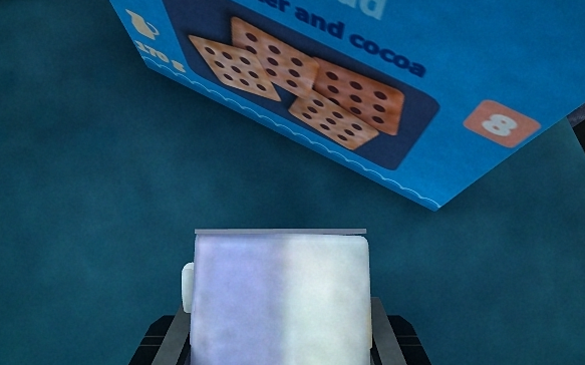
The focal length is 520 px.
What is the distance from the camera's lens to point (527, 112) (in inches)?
4.55

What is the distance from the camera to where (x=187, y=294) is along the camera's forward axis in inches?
4.93

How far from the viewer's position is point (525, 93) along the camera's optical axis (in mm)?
110

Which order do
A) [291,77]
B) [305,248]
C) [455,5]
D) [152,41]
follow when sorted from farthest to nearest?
[152,41], [291,77], [305,248], [455,5]

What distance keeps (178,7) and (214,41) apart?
1.5 cm

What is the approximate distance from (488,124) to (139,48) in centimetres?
14.0

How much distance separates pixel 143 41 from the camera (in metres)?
0.197

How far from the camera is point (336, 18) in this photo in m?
0.119

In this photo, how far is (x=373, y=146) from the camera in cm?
17.9

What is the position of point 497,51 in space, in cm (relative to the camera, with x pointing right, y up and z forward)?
(4.0, 2.6, 10.2)

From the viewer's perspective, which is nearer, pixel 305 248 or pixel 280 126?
pixel 305 248

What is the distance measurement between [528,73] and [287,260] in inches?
2.49

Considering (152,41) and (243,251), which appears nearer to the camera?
(243,251)

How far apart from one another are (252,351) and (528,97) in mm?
80

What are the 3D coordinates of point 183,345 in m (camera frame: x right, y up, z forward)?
(-0.024, -0.035, 0.113)

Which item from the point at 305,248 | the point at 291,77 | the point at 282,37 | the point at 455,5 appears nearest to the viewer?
the point at 455,5

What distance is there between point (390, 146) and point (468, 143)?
33 millimetres

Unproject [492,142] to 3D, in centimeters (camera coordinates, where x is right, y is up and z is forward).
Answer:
(5.2, 1.0, 13.6)

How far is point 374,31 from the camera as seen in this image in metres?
0.117

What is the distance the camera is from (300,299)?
0.374 ft

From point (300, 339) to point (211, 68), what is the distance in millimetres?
111

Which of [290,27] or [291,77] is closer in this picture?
[290,27]

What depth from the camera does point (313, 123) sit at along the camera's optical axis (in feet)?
0.616
